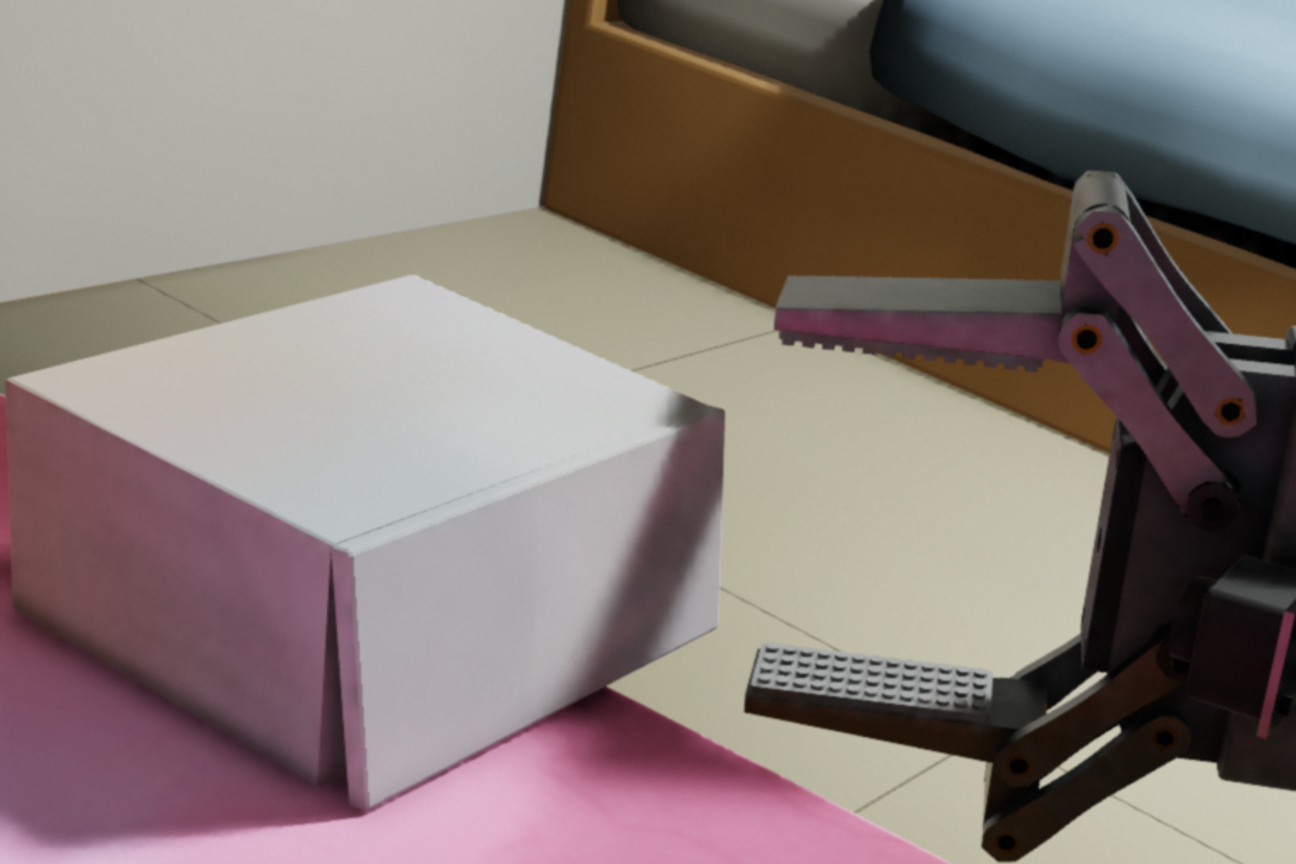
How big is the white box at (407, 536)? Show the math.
Physical span ≈ 13.9 cm
Edge pixels: (48, 629), (723, 456)
Apparent span = √((723 − 48)² + (629 − 456)²) = 697 px
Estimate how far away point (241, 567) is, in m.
0.347
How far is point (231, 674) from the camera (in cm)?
36.1
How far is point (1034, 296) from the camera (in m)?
0.401
